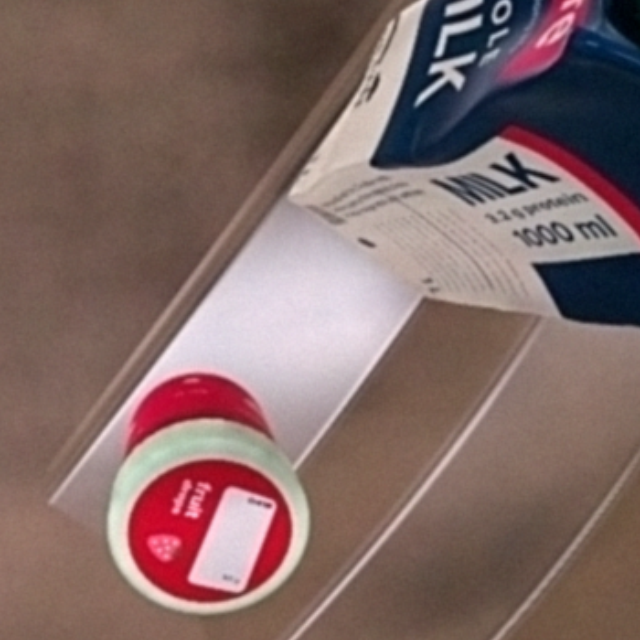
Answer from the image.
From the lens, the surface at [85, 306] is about 27 cm away.
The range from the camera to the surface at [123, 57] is 26 cm.
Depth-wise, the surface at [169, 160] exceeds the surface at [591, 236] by 13 cm.
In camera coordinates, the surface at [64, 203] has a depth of 26 cm.
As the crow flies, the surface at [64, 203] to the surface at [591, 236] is 21 cm.
